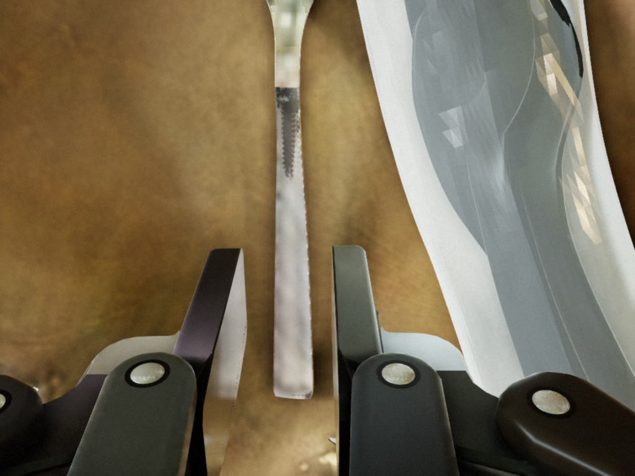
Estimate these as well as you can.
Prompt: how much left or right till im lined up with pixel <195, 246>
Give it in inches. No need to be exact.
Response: 1 inch to the left

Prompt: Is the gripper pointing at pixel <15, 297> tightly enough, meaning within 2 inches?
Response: nope

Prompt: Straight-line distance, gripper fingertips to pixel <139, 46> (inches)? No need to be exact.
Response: ~3 inches

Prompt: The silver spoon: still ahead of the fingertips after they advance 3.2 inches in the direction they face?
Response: nope

